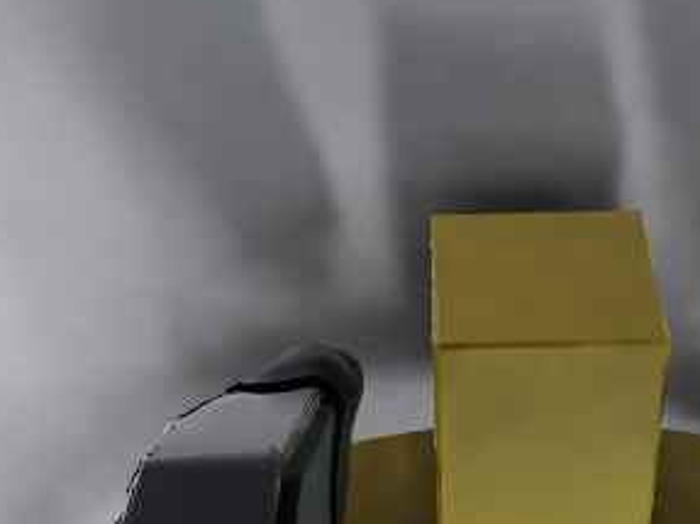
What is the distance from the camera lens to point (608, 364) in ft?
0.292

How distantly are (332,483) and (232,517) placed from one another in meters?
0.026

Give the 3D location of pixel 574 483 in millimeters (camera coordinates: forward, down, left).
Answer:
(95, 14, -14)

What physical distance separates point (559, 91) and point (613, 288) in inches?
0.61

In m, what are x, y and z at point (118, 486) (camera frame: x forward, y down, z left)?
(0.130, 0.019, 0.020)

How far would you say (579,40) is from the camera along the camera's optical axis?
0.321 ft

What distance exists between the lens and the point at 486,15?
98 millimetres

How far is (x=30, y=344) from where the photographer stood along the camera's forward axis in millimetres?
121

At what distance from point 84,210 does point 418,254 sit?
2.5 cm

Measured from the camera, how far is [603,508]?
0.097m

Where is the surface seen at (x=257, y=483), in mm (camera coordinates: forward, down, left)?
(72, 11, 4)

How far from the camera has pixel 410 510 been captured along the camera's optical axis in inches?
4.14

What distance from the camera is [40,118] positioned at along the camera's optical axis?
108mm

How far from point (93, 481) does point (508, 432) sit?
50mm

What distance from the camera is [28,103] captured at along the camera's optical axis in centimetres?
10.7

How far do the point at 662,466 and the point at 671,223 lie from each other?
0.018m

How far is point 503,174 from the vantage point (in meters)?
0.105
